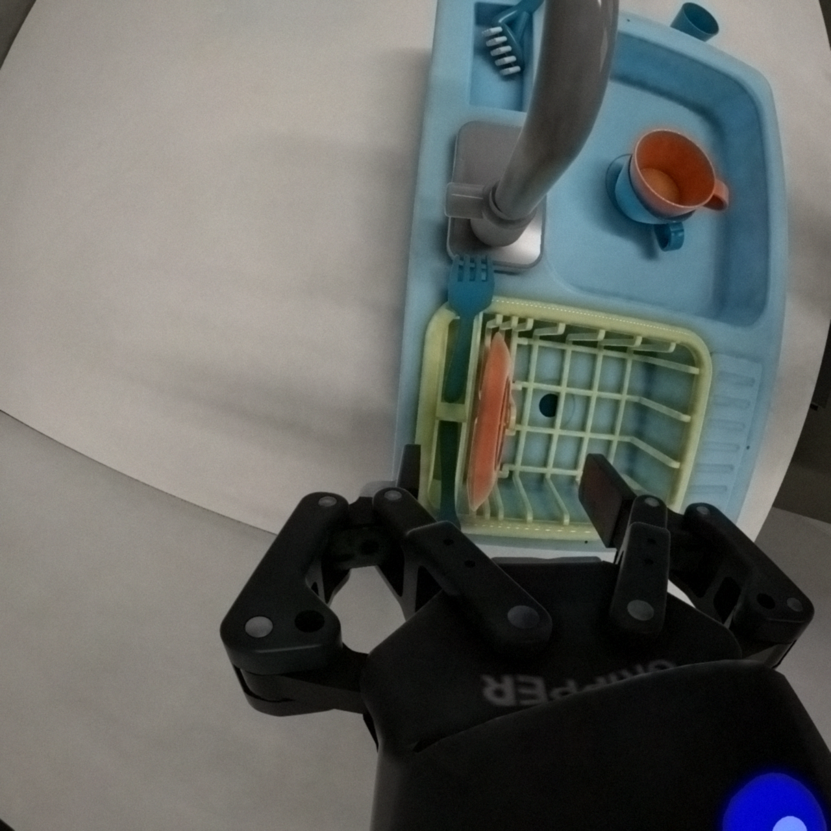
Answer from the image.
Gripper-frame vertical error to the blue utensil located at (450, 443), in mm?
28 down
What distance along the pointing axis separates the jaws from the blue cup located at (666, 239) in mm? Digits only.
122
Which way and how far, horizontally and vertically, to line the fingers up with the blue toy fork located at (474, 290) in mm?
8 to the left, 66 up
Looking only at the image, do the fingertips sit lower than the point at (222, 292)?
yes
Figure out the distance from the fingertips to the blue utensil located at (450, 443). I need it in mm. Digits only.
88
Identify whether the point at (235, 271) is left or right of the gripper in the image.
left
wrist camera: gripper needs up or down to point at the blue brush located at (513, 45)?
up
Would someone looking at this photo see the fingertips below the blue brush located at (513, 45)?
yes
